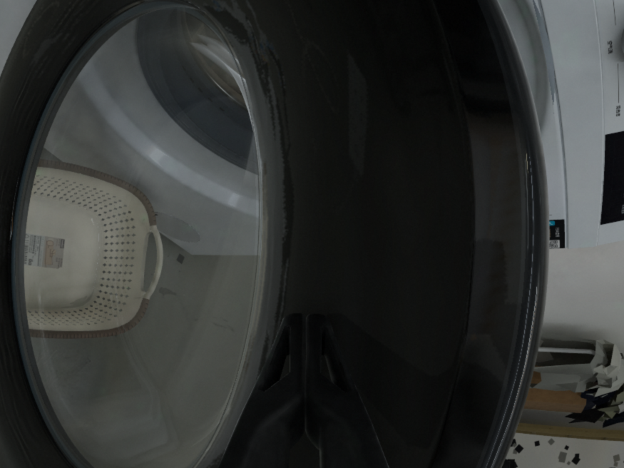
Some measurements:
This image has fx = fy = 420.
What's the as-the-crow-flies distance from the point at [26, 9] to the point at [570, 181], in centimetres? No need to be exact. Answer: It comes to 58 centimetres.
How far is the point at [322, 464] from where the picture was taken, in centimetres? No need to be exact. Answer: 6 centimetres.
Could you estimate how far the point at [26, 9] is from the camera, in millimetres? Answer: That's 322 millimetres.
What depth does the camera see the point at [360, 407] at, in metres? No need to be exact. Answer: Depth: 0.07 metres.
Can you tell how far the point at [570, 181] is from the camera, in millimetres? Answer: It's 373 millimetres away.
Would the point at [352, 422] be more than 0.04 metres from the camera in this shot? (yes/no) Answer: yes
